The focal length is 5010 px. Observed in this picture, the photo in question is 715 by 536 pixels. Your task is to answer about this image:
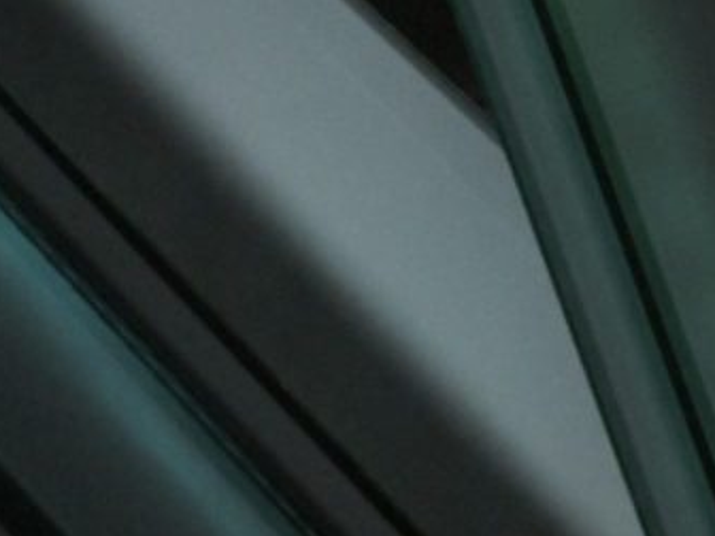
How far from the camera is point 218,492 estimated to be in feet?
0.995

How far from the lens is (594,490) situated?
0.387 m

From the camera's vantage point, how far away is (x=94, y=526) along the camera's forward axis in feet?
0.997

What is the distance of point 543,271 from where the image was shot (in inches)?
15.33

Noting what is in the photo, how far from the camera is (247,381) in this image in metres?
0.299

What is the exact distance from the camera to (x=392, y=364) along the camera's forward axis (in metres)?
0.389

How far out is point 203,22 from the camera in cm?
39.4

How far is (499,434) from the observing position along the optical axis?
0.388 meters
